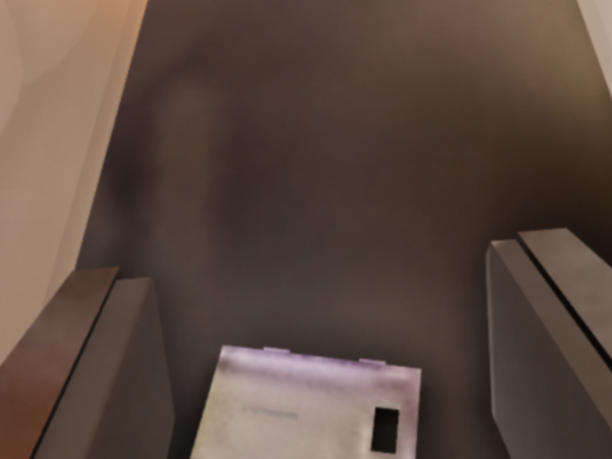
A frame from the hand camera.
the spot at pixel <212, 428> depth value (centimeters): 8.1
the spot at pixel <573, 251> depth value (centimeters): 7.1
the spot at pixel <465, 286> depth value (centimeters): 9.6
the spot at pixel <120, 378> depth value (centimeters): 5.9
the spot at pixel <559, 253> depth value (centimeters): 7.0
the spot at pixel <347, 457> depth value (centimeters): 7.9
